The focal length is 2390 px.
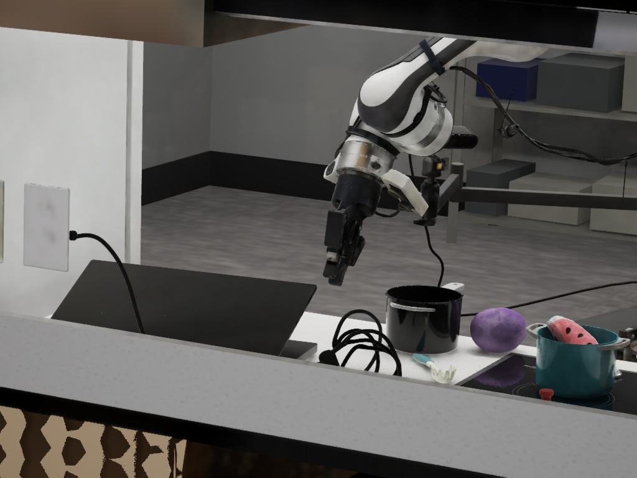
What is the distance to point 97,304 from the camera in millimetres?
3477

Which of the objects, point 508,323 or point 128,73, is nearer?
point 508,323

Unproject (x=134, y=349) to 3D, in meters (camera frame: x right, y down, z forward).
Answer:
(-0.244, 0.146, 3.171)

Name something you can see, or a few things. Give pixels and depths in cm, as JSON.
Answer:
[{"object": "black pot", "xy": [410, 307], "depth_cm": 350.0}, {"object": "cream pasta fork", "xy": [436, 370], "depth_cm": 341.2}, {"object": "black cable", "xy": [349, 313], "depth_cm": 333.9}, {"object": "purple eggplant plush", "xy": [502, 333], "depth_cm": 353.3}, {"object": "teal pot", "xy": [555, 358], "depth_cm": 329.8}]

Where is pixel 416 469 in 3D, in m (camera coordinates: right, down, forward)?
(0.123, 0.290, 3.016)

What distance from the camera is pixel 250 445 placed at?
311.8 cm

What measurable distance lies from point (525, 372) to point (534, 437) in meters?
0.506

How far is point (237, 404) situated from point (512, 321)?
22.99 inches

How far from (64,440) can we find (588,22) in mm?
950

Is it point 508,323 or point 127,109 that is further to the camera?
point 127,109

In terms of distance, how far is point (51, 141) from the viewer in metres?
3.760

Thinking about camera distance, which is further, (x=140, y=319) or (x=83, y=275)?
(x=83, y=275)

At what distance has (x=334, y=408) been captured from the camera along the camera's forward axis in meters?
3.053

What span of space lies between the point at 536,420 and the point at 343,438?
0.879 ft

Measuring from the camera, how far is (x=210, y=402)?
10.278ft

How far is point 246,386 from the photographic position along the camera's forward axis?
3.105 m

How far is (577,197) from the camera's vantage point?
430.9cm

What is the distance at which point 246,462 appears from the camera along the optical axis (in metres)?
3.328
